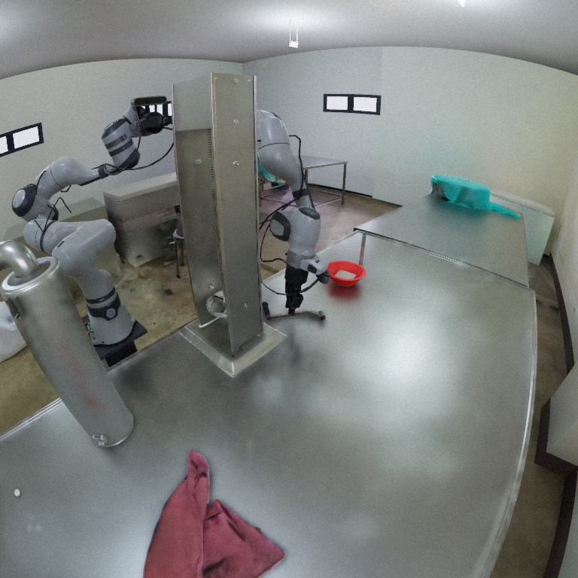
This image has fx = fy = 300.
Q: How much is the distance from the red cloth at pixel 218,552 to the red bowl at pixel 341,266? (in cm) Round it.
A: about 116 cm
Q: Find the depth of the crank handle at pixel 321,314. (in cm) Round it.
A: about 103 cm
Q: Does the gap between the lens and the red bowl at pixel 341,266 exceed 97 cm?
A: yes
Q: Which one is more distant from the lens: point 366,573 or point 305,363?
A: point 305,363
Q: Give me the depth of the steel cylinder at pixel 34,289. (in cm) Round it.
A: about 36 cm
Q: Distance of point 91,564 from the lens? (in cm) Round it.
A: about 32 cm
